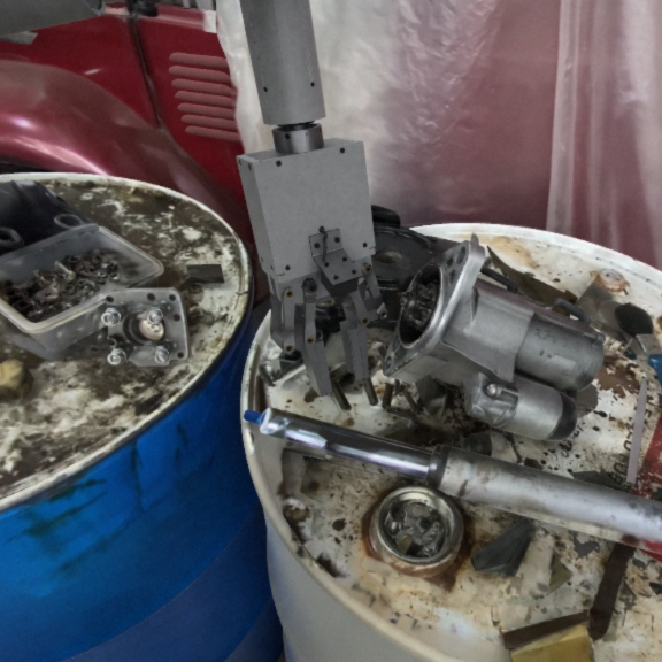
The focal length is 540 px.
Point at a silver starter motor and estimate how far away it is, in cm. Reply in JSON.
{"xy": [444, 328], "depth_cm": 43.9}
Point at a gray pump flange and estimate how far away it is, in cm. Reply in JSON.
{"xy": [155, 320], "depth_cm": 49.9}
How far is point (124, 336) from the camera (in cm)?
52.1
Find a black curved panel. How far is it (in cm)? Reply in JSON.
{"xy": [28, 221], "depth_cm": 60.9}
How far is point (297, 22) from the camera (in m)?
0.355
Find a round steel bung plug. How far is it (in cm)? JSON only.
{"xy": [447, 515], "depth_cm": 44.1}
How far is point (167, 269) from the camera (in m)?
0.675
